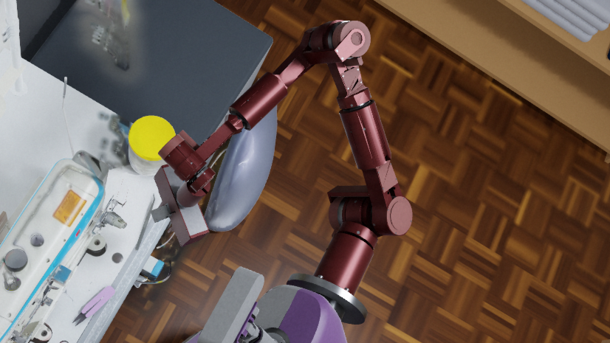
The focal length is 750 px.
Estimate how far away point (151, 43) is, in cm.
203.7
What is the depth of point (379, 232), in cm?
154.6
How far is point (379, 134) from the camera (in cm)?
145.8
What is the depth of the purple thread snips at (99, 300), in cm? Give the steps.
Real size ≈ 10.2 cm
Edges: (78, 319), (113, 288)
Size in pixels = √((113 - 78)² + (319 - 288)²) = 47 px
Depth = focal length × real size / size in pixels = 750 × 10.2 / 47 = 162.8 cm
